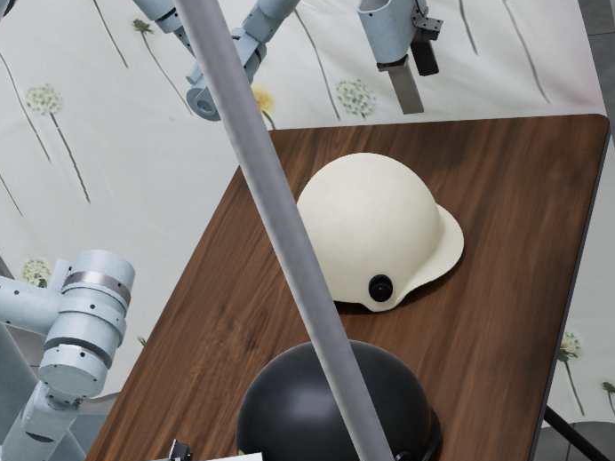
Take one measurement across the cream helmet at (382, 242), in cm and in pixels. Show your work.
Real size ≈ 20.6 cm
Edge pixels: (330, 162), (413, 289)
Size in the image = sqrt((413 - 330)^2 + (289 - 162)^2) = 152 px
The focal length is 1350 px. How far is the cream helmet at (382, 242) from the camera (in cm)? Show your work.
Distance = focal length * real size / size in the image = 1350 * 20.6 / 152 = 183.0 cm
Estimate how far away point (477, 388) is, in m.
1.661
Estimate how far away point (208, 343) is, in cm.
190.2
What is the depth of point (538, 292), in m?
1.754
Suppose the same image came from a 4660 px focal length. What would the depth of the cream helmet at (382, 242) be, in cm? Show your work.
Distance = focal length * real size / size in the image = 4660 * 20.6 / 152 = 631.6 cm
